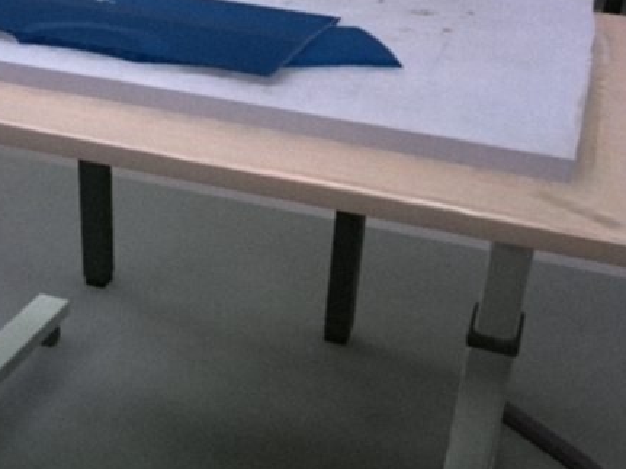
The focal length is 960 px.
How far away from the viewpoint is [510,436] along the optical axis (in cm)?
147.7

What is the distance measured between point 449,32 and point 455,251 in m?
1.036

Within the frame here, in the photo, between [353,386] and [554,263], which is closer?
[353,386]

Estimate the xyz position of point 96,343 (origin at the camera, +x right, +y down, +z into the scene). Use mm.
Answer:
(-365, 184, 1598)

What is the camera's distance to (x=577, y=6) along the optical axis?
109.9 cm

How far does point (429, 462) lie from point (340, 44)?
736 mm

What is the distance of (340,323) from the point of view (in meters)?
1.628

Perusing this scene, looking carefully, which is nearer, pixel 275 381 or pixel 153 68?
pixel 153 68

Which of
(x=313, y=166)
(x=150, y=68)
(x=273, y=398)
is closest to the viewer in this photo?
(x=313, y=166)

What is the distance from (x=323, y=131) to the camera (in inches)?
29.83

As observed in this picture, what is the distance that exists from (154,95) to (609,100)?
1.353 feet

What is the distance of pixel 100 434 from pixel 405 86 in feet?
2.674

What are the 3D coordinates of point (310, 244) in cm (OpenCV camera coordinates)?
(-0.6, 2.1, 195.2)

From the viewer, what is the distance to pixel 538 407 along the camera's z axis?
154.5cm

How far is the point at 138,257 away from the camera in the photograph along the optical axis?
1.855m

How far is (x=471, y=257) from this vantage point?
1956 millimetres

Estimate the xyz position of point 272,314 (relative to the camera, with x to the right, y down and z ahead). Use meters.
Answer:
(-0.073, 0.143, 1.718)

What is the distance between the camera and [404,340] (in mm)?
1679

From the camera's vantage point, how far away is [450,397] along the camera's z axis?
1.550m

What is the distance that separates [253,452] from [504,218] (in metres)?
0.834

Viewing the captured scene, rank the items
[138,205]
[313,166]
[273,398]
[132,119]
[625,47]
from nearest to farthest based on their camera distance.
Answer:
[313,166] → [132,119] → [625,47] → [273,398] → [138,205]

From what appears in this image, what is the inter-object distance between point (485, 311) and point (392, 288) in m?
0.957

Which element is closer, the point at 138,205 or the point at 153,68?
the point at 153,68
